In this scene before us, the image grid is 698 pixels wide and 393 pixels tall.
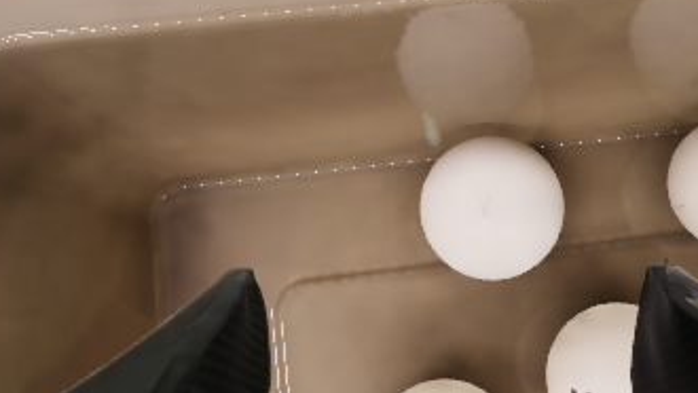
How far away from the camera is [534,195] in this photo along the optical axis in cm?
20.0

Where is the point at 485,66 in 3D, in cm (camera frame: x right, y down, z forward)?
(3.3, -3.1, 18.4)

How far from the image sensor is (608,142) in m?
0.240

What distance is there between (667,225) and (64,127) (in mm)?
173

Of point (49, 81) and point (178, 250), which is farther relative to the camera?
point (178, 250)

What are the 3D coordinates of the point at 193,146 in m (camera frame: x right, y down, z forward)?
(-0.040, -0.013, 0.214)

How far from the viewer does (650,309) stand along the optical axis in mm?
109

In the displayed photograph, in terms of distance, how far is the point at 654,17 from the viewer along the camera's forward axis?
0.168 metres

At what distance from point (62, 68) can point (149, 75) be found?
16mm

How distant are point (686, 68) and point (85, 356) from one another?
16.6 centimetres

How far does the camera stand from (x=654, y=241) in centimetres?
23.6

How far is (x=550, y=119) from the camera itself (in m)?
0.222

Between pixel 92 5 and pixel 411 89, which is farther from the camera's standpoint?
pixel 411 89

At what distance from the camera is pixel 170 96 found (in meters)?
0.182

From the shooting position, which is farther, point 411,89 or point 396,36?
point 411,89

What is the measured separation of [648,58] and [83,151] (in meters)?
0.140

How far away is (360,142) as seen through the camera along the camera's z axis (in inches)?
8.82
